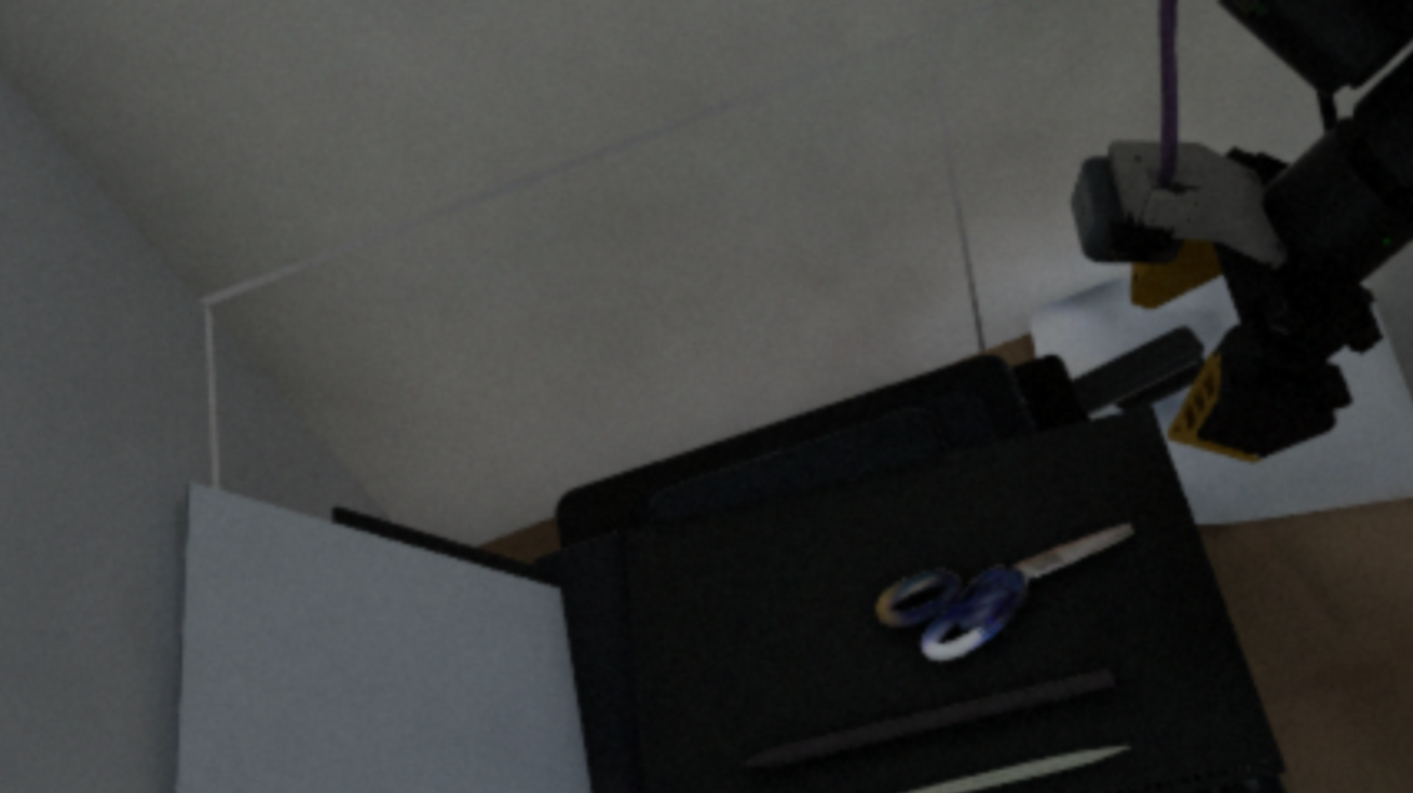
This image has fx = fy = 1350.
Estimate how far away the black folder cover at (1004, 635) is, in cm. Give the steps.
Real size ≈ 29.8 cm
Endpoints: (637, 717), (1220, 588)
Size in pixels = √((1220 - 637)² + (717 - 588)²) = 597 px
Distance from the camera = focal length · real size / size in pixels = 1350 · 29.8 / 597 = 67.4 cm
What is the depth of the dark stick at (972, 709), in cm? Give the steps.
Real size ≈ 18.4 cm
Endpoints: (739, 765), (1114, 676)
Size in pixels = √((1114 - 739)² + (765 - 676)²) = 385 px
Distance from the camera = focal length · real size / size in pixels = 1350 · 18.4 / 385 = 64.5 cm
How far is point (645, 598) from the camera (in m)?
0.724
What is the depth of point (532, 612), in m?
0.717
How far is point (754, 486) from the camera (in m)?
0.753
